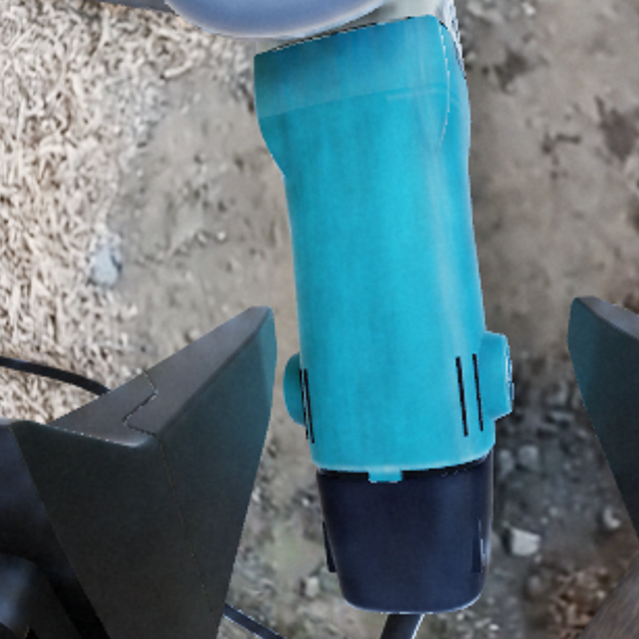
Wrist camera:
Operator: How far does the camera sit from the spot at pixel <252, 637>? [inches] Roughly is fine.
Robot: around 10 inches
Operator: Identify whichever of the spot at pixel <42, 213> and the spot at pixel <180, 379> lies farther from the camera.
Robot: the spot at pixel <42, 213>
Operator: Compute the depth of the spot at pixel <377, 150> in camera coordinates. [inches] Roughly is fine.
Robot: around 6 inches
